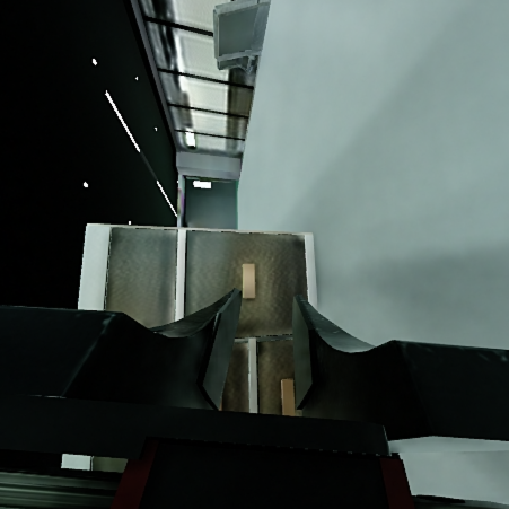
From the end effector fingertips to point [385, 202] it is 0.097 m.
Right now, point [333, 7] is 0.282 m from the gripper tips.
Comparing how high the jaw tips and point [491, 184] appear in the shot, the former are lower.
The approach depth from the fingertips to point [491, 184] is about 0.005 m.
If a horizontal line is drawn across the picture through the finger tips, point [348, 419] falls below it.
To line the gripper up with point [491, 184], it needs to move 0.091 m to the right.
